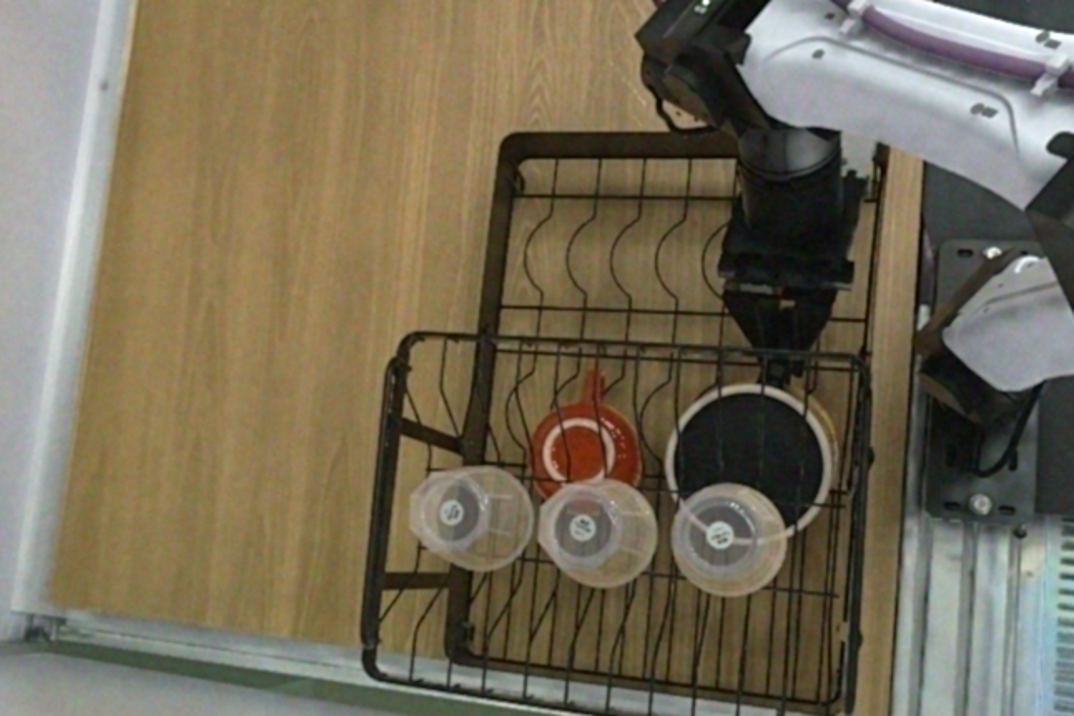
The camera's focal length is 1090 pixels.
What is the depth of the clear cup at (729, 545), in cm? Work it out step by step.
True size ≈ 6.2 cm
Edges: (729, 483), (729, 595)
Size in the image = 595 − 483 = 112 px
Distance from the camera = focal length × true size / size in the image = 1090 × 6.2 / 112 = 60.3 cm
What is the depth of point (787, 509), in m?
0.682
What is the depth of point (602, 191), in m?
0.887
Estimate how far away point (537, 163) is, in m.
0.905
